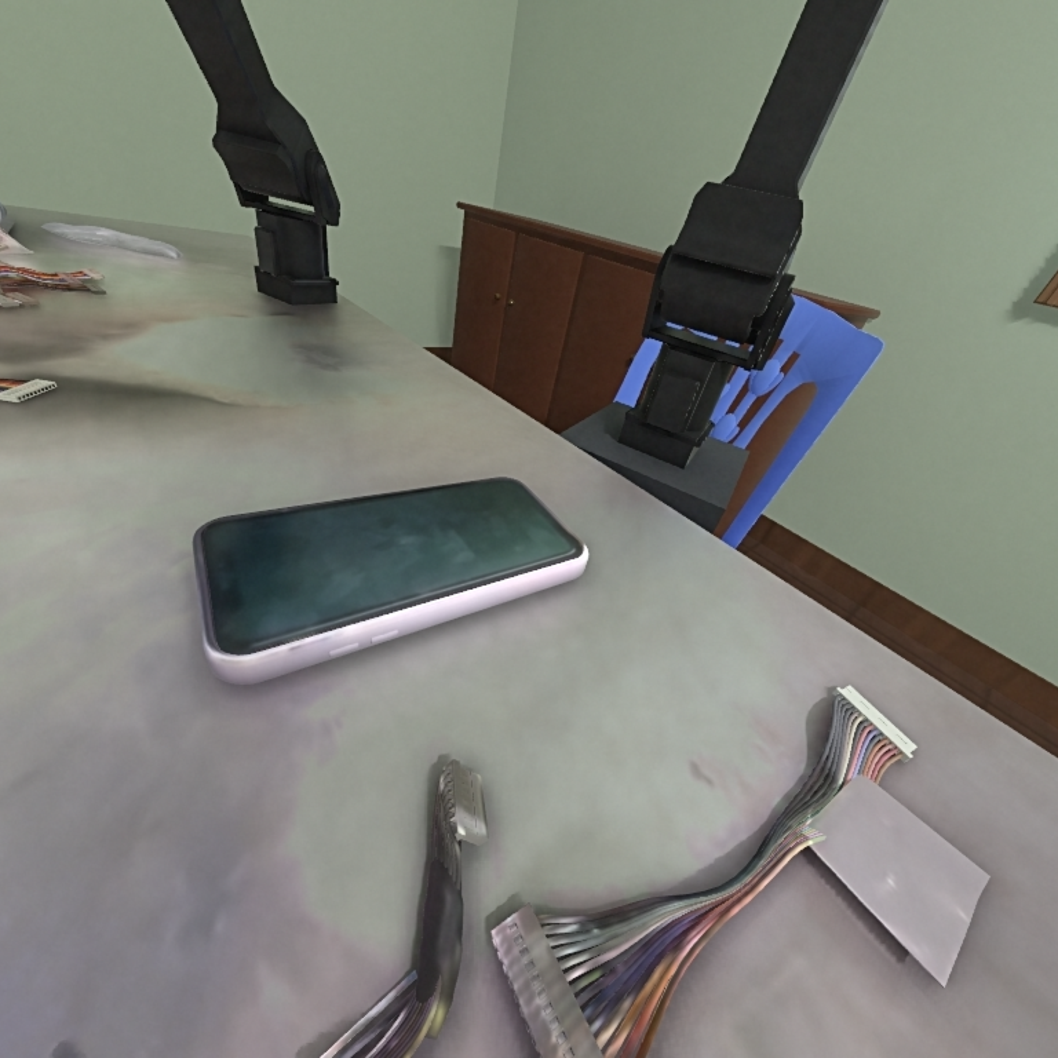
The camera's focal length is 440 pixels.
Question: What's the biggest dimension of the smartphone?
Options: 8 cm | 16 cm
Answer: 16 cm

Question: The smartphone at x=347, y=550 from the multicolour ribbon cable at x=24, y=391, distance?
Options: 23 cm | 43 cm
Answer: 23 cm

Question: At what distance from the camera does the smartphone appear?
Options: 8 cm | 18 cm | 28 cm | 12 cm
Answer: 18 cm

Question: Please identify which of the multicolour ribbon cable at x=24, y=391 and the translucent plastic bag at x=79, y=232 is nearest the camera.
Options: the multicolour ribbon cable | the translucent plastic bag
Answer: the multicolour ribbon cable

